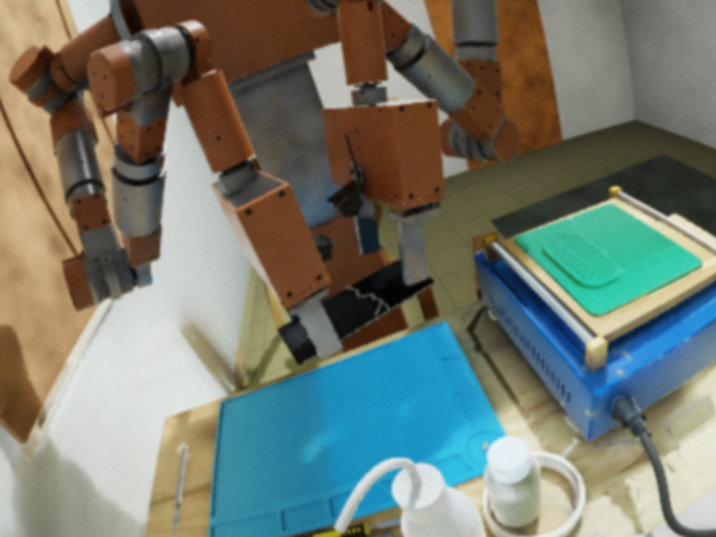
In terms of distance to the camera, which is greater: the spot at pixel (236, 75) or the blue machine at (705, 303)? spot at pixel (236, 75)
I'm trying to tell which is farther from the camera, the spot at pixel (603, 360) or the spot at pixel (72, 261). spot at pixel (72, 261)
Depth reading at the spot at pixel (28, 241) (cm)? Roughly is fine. 79
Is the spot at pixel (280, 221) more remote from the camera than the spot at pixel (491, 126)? no
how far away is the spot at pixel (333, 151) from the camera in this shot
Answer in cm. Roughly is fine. 44
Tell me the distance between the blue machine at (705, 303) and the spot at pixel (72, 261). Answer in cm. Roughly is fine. 76
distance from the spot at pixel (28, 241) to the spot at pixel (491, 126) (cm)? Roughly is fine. 102
